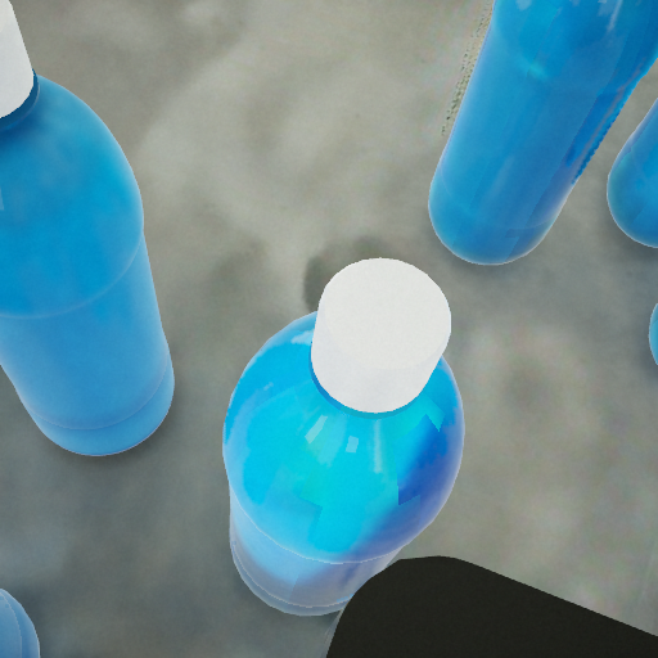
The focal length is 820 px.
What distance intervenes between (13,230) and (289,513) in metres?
0.120

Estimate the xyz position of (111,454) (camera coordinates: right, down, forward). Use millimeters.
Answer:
(-114, 66, 429)

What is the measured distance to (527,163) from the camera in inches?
15.84

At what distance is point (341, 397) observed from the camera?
0.649 feet

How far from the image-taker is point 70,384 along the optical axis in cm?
34.3

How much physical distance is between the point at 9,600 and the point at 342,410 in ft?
0.736

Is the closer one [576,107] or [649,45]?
[649,45]

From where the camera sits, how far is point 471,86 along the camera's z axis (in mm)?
406

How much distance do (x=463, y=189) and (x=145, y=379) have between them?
0.197 m

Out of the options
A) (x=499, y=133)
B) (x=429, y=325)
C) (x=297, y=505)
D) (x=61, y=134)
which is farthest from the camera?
(x=499, y=133)

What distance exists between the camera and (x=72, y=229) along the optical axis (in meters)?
0.259

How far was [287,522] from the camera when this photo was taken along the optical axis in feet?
0.774

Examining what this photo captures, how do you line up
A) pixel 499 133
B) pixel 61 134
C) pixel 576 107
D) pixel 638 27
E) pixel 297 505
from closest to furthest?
1. pixel 297 505
2. pixel 61 134
3. pixel 638 27
4. pixel 576 107
5. pixel 499 133

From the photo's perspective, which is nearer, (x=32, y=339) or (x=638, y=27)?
(x=32, y=339)

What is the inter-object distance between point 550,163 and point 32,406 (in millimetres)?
274

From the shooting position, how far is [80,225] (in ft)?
0.854

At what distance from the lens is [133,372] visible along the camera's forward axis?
14.26 inches

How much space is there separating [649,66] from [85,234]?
0.250 meters

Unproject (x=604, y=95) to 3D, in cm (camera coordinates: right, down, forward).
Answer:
(12.1, -10.2, 35.9)

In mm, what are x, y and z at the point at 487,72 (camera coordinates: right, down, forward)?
(74, -120, 382)

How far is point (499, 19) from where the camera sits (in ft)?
1.172

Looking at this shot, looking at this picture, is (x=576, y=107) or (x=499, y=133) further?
(x=499, y=133)

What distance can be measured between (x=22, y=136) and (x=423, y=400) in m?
0.139
